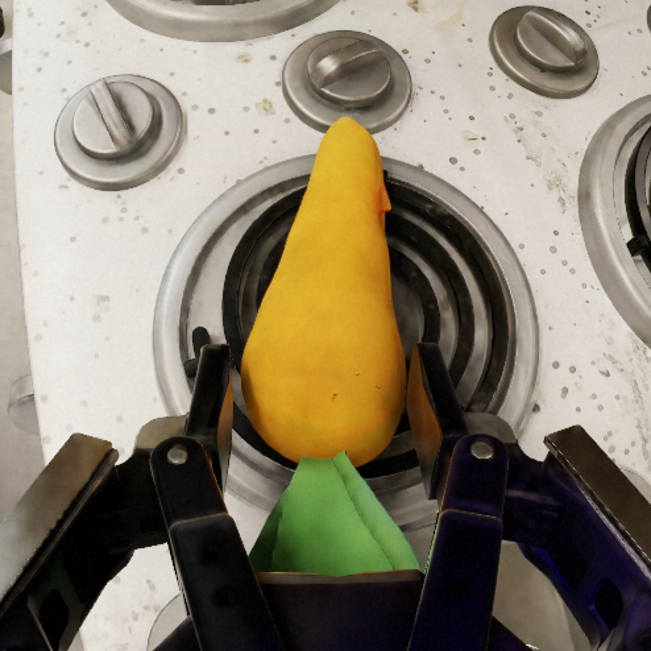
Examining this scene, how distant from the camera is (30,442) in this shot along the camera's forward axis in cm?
74.9

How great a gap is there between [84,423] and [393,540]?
0.115 metres

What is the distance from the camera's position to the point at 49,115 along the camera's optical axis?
0.788 feet

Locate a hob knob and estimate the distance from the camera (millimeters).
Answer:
(568, 42), 240 millimeters

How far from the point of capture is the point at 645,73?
262 mm

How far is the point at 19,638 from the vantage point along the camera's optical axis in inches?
3.42

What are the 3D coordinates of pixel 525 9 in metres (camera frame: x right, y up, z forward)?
(0.095, 0.144, 0.263)

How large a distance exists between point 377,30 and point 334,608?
0.779 feet

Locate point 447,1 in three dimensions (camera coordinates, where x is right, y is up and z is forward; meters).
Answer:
(0.058, 0.148, 0.267)

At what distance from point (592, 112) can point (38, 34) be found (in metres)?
0.253

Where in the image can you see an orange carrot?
(297, 356)

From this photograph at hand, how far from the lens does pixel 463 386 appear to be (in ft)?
0.696

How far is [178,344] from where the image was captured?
0.206m

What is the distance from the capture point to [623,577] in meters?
0.105

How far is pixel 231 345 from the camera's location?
20.0cm
